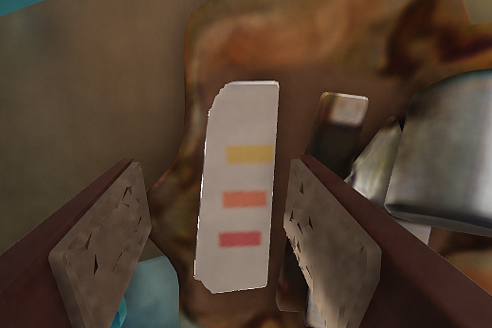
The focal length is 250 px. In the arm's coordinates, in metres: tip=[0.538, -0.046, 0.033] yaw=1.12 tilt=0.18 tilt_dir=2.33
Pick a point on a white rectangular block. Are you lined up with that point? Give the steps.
White rectangular block: pixel (231, 165)
Spot straight below the gripper: (214, 185)
Error right in the image: about 0.006 m
Error up in the image: about 0.006 m
Image right, in the arm's axes = (cos(yaw), sin(yaw)) = (cos(1.12), sin(1.12)) = (0.436, 0.900)
Image up, in the arm's axes = (-sin(yaw), cos(yaw)) = (-0.900, 0.436)
Move = error right * image right + error up * image up = 0.006 * (0.436, 0.900) + 0.006 * (-0.900, 0.436) = (-0.003, 0.008) m
Goal = tip + move = (0.538, -0.046) + (-0.003, 0.008) = (0.535, -0.038) m
Distance to move = sqrt((-0.003)^2 + 0.008^2) = 0.009 m
Lined up (within 0.02 m)? 0.009 < 0.02, so yes
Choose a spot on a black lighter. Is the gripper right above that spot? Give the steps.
Black lighter: pixel (337, 145)
Spot straight below the gripper: (214, 185)
Error right in the image: about 0.046 m
Error up in the image: about 0.011 m
Image right, in the arm's axes = (cos(yaw), sin(yaw)) = (cos(1.12), sin(1.12)) = (0.436, 0.900)
Image up, in the arm's axes = (-sin(yaw), cos(yaw)) = (-0.900, 0.436)
Move = error right * image right + error up * image up = 0.046 * (0.436, 0.900) + 0.011 * (-0.900, 0.436) = (0.010, 0.046) m
Goal = tip + move = (0.538, -0.046) + (0.010, 0.046) = (0.548, 0.000) m
Distance to move = sqrt(0.010^2 + 0.046^2) = 0.047 m
Lined up (within 0.02 m)? 0.047 >= 0.02, so no
